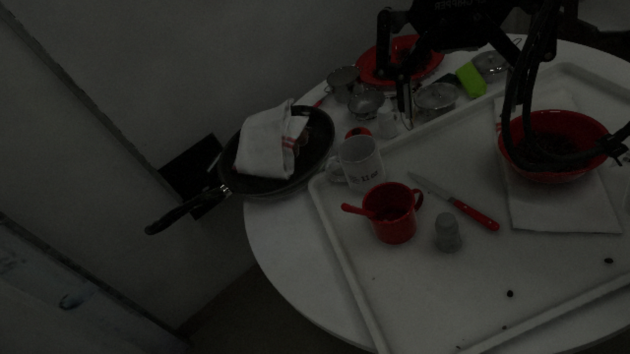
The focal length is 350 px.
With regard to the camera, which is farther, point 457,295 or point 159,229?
point 159,229

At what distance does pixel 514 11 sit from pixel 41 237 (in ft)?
7.10

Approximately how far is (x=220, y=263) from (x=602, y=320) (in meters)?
1.20

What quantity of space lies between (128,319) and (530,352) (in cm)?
122.5

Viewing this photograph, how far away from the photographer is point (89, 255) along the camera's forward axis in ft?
3.50

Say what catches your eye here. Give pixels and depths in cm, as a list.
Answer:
- white mug (369, 175): 69.6 cm
- white towel (272, 137): 84.6 cm
- red-handled spoon (396, 216): 66.0 cm
- red mug (396, 193): 64.1 cm
- black frying pan (320, 141): 90.4 cm
- knife (465, 208): 62.6 cm

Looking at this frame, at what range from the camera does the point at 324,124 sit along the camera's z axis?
0.91m

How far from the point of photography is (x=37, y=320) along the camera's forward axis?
0.80 metres

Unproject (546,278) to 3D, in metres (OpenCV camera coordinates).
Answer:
(0.340, 0.150, 0.516)

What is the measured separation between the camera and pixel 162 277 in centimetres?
126.1

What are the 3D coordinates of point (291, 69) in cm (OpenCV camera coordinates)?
(-7.7, -36.0, 117.2)

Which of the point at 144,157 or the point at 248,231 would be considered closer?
the point at 248,231

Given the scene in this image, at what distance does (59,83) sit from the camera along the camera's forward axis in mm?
837

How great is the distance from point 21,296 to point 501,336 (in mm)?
939

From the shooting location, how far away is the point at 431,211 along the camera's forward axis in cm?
65.5

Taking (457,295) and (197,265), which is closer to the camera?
(457,295)

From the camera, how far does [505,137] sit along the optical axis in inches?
7.91

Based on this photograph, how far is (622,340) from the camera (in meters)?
1.02
